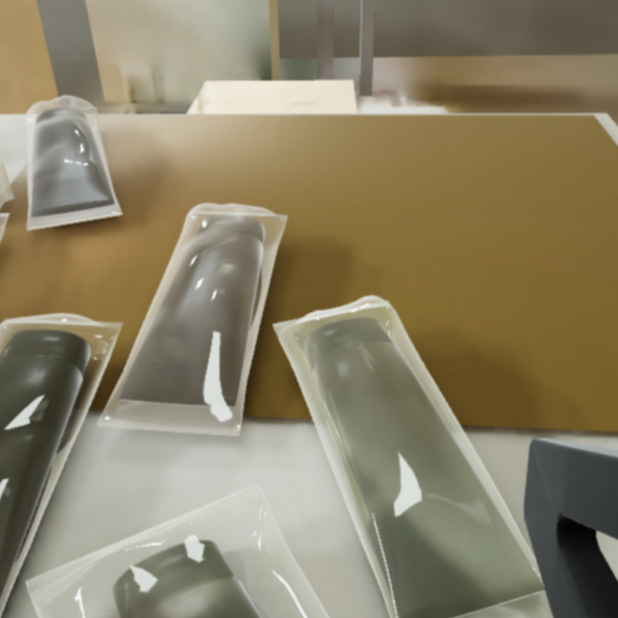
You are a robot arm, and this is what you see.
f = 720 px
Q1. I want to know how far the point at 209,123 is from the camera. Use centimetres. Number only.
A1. 56.6

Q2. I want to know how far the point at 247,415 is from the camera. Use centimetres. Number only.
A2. 30.9

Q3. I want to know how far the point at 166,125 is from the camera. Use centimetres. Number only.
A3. 56.4

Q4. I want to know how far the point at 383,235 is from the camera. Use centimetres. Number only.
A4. 42.7

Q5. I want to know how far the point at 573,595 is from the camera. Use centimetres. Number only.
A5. 9.7

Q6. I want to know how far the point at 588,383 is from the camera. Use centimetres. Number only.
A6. 32.2

